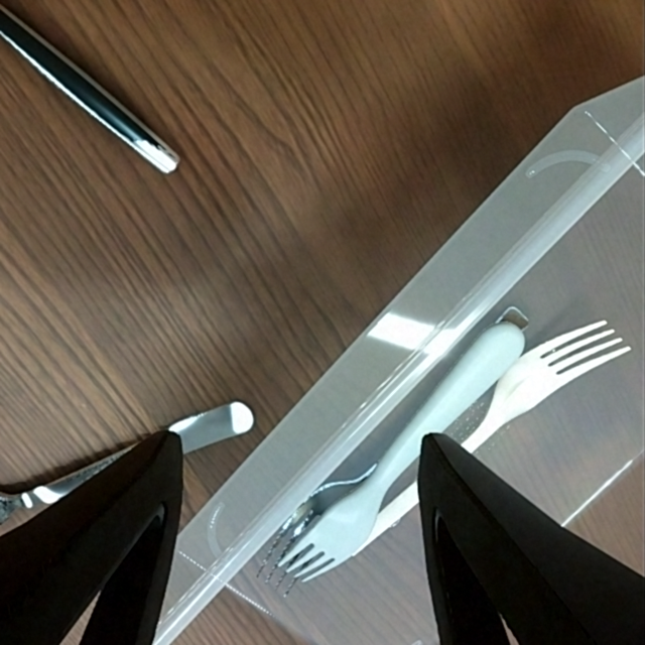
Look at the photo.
(1) Horizontal and vertical move so the jaws point at the white plastic fork at column 338, row 528? Spell it out.
Solution: right: one centimetre; down: twelve centimetres
(2) Point column 100, row 14: left or right of the hand?
Solution: left
(3) Find the left/right offset of point column 50, row 112 relative to the tips of the gripper. Spell it out.
Solution: left: eleven centimetres
(4) What's the vertical misalignment between the gripper heading and point column 50, row 112, seen in the wrist cam? Spell it out.
Solution: up: five centimetres
(5) What horizontal-and-vertical displacement aligns the gripper with point column 184, row 21? Spell it out.
Solution: left: five centimetres; up: eight centimetres
(6) Per the end effector's camera, does it need to go up or down to point at point column 100, row 14?
Solution: up
